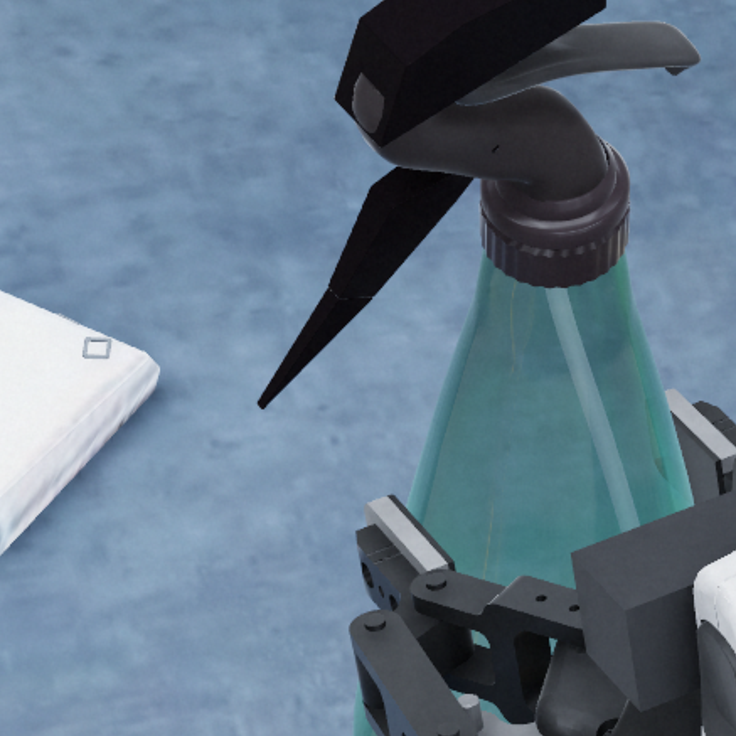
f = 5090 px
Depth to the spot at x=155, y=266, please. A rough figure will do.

About 1.5m from the camera.

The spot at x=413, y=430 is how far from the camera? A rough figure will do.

Somewhere near 1.4m.

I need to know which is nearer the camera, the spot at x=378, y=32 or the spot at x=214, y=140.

The nearer one is the spot at x=378, y=32.

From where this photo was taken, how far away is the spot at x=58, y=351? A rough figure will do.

Somewhere near 1.4m.

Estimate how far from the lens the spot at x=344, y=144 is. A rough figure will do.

Close to 1.5m.

